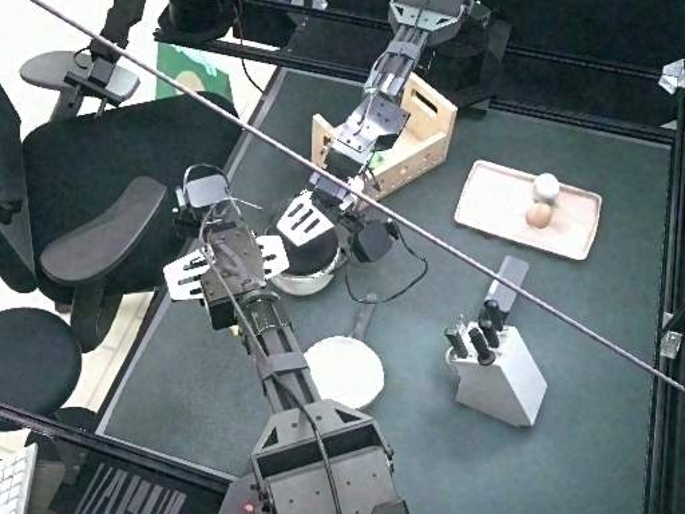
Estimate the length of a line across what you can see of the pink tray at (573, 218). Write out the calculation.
Physical size ≈ 22.4 cm
Opposite edges: (463, 190), (595, 230)
Size in the image = √((595 - 463)² + (230 - 190)²) = 138 px
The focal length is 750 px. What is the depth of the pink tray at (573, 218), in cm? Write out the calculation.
Distance = focal length × physical size / size in the image = 750 × 22.4 / 138 = 121.7 cm
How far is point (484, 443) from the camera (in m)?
1.042
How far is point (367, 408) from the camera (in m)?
1.079
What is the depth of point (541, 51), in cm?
147.6
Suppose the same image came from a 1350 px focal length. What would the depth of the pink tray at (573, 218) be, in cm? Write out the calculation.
Distance = focal length × physical size / size in the image = 1350 × 22.4 / 138 = 219.1 cm
